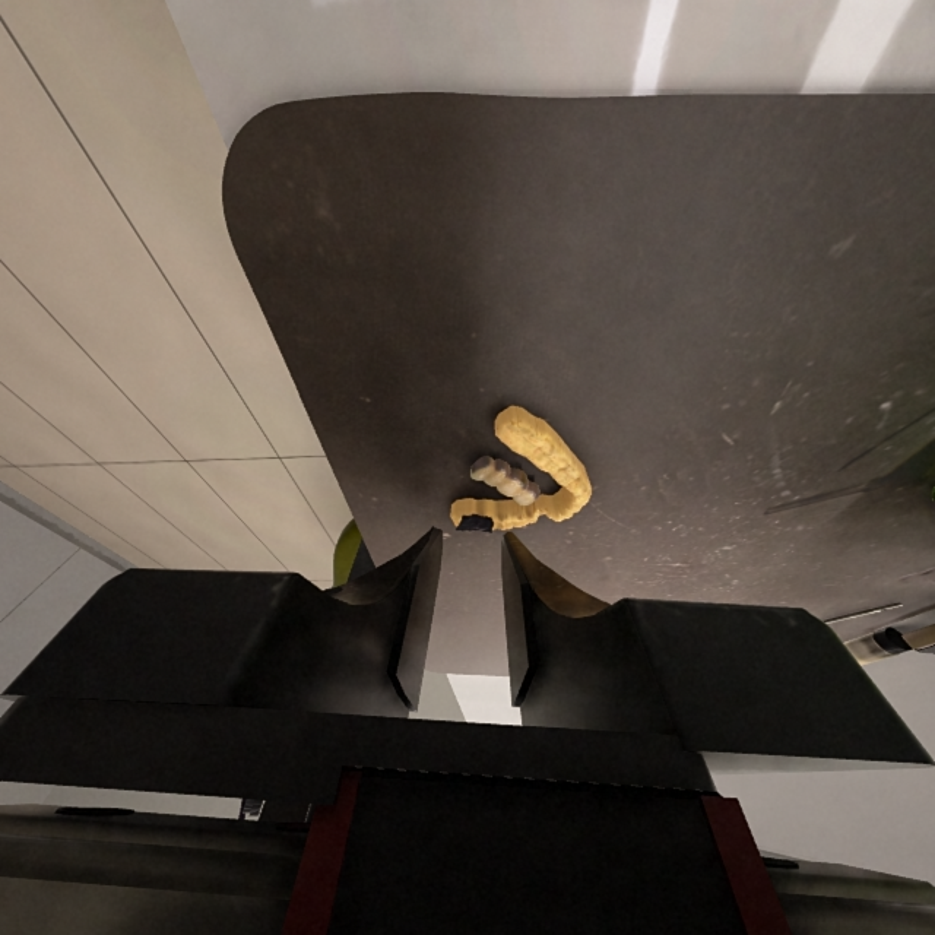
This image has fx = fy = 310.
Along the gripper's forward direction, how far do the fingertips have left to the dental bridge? 1.1 cm ahead.
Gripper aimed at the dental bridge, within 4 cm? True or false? true
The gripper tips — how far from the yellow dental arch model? 5.3 cm in a straight line.
